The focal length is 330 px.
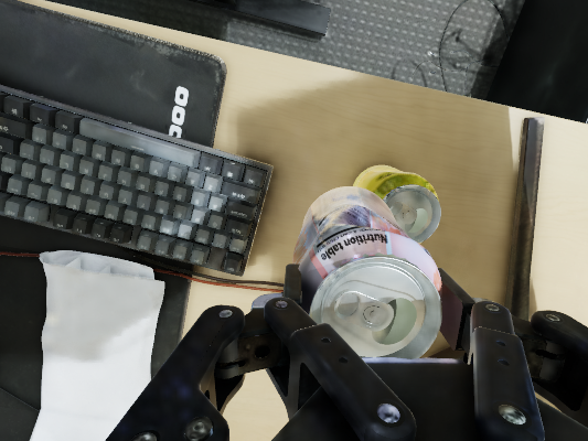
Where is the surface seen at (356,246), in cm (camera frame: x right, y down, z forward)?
(2.6, 1.1, 13.5)

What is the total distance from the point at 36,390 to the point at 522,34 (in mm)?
1364

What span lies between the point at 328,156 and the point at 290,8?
2.536ft

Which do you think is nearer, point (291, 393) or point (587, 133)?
point (291, 393)

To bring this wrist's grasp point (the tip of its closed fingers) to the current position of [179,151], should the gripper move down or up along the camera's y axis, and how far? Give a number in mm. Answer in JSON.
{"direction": "up", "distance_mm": 100}

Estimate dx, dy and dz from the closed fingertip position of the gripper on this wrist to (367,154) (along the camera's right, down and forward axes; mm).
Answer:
(50, -104, 207)

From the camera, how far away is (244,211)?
36.6 cm

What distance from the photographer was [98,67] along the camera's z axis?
0.357 meters

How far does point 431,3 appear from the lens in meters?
1.000

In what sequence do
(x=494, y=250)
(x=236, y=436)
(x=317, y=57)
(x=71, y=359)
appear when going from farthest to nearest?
(x=317, y=57)
(x=236, y=436)
(x=71, y=359)
(x=494, y=250)

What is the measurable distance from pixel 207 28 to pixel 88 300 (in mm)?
935

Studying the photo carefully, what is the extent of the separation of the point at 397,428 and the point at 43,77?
44.8cm

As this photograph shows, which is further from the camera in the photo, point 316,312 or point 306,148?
point 306,148

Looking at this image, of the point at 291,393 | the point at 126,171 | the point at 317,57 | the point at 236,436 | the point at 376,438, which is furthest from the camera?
the point at 317,57

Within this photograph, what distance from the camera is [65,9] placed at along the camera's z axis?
0.346 m

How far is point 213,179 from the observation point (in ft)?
1.174

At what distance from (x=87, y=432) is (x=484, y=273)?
55.7cm

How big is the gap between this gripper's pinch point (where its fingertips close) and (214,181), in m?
0.234

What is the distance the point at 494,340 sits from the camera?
91 mm

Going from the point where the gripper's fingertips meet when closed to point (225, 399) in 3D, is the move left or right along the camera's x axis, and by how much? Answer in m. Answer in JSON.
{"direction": "left", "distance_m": 0.056}

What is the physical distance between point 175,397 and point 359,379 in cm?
4.2

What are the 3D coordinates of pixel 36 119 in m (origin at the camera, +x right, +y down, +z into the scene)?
(-0.252, -0.100, 0.347)

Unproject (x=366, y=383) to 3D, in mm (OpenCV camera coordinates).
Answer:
(17, 37, 76)

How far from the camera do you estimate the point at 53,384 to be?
0.448 metres

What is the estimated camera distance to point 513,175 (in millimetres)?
378

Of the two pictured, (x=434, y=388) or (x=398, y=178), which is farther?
(x=398, y=178)

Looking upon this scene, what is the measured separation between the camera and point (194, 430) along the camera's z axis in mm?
69
